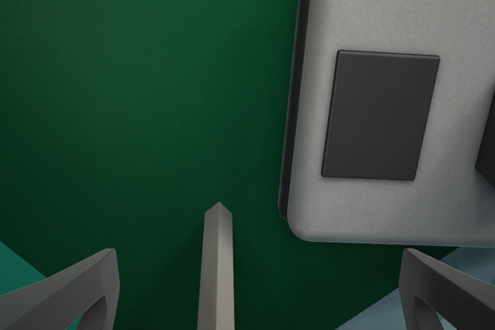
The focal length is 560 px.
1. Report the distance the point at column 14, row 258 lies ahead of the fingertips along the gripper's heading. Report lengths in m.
0.124 m
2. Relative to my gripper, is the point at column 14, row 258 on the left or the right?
left
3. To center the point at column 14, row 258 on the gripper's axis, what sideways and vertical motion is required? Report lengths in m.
left 0.134 m, down 0.082 m
